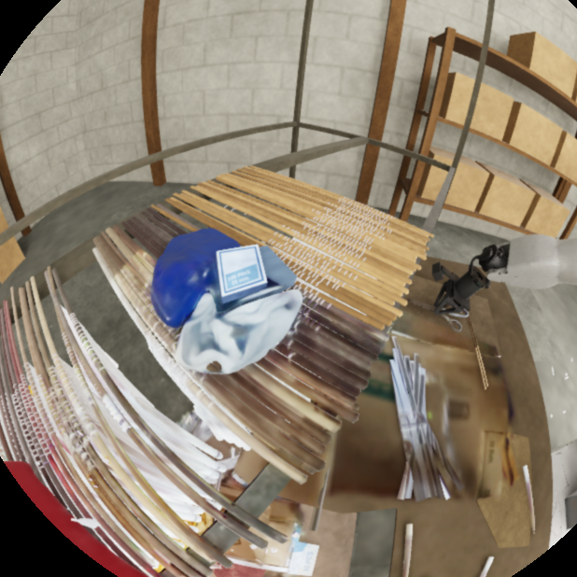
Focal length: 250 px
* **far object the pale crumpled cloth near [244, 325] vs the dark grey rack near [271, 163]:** the dark grey rack
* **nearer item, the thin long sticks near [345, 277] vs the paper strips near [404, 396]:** the thin long sticks
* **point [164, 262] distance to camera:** 29.9 cm
